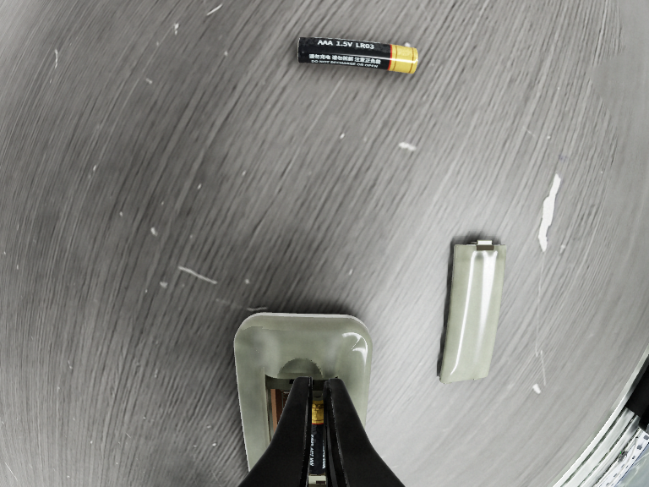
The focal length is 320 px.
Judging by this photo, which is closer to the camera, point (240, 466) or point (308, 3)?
point (308, 3)

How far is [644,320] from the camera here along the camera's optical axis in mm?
128

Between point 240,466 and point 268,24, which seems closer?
point 268,24

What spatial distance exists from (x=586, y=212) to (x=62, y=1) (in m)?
0.295

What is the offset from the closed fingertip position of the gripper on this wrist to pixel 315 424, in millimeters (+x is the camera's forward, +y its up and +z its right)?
(5, -17, -1)

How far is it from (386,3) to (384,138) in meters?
0.061

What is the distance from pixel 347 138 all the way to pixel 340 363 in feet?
0.259

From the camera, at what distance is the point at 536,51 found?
0.354 ft

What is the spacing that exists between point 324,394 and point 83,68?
6.76 inches

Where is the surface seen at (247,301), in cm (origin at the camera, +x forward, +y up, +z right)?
(11.9, -2.2, -3.0)

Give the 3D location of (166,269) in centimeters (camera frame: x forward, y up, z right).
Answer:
(11.7, -1.0, -6.3)

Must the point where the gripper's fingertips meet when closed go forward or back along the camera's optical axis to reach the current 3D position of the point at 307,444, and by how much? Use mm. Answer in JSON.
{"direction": "back", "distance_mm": 35}

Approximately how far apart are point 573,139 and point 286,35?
0.135m

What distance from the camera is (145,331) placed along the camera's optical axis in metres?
0.120

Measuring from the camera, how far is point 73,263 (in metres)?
0.115

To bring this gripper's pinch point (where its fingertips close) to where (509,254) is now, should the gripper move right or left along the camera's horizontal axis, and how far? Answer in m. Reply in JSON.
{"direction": "right", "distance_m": 0.079}

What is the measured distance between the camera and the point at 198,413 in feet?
0.412

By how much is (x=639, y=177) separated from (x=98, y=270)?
28.1cm

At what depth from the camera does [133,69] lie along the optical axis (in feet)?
0.347

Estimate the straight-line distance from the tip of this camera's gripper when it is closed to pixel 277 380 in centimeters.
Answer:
1.5

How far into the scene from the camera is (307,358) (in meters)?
0.099

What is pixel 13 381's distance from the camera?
12.4cm

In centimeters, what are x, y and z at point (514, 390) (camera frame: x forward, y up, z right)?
(12.9, -7.3, 9.4)

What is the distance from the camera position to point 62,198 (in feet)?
0.366
